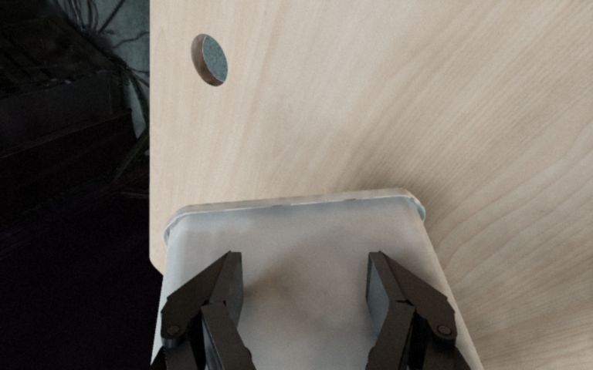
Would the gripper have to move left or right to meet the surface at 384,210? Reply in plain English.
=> The surface at 384,210 is positioned to the gripper's right.
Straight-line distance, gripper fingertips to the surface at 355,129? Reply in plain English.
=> The distance from the fingertips to the surface at 355,129 is 142mm.
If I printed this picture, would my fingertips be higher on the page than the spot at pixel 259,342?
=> Yes.
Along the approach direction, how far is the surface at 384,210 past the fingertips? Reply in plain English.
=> The axial distance from the jaws to the surface at 384,210 is 50mm.
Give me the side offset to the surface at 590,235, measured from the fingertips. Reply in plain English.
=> I need to move sideways to line up with the surface at 590,235, and the move is 181mm right.
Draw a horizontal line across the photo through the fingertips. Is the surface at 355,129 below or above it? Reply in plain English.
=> In the photo, the surface at 355,129 is above the fingertips.
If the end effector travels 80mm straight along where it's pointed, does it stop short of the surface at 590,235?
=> no
